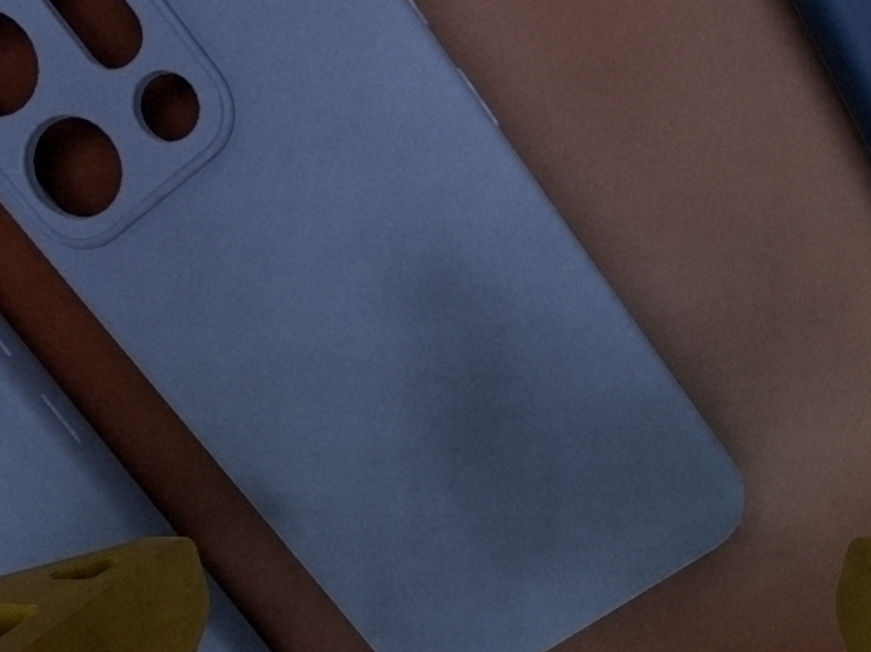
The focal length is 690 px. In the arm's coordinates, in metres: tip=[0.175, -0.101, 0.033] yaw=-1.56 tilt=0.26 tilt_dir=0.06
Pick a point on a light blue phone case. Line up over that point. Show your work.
Light blue phone case: at (334, 263)
Where the gripper would land: (520, 492)
Gap right in the picture ≈ -0.030 m
Gap up in the picture ≈ 0.039 m
Picture right, in the arm's axes = (cos(yaw), sin(yaw)) = (cos(-1.56), sin(-1.56)) = (0.011, -1.000)
Picture up, in the arm's axes = (-sin(yaw), cos(yaw)) = (1.000, 0.011)
Move = gap right × picture right + gap up × picture up = -0.030 × (0.011, -1.000) + 0.039 × (1.000, 0.011) = (0.039, 0.030) m
New position = tip + move = (0.175, -0.101) + (0.039, 0.030) = (0.214, -0.071) m
Length of the move = √(0.039² + 0.030²) = 0.049 m
Lined up to begin with (within 0.02 m)? 0.049 ≥ 0.02, so no
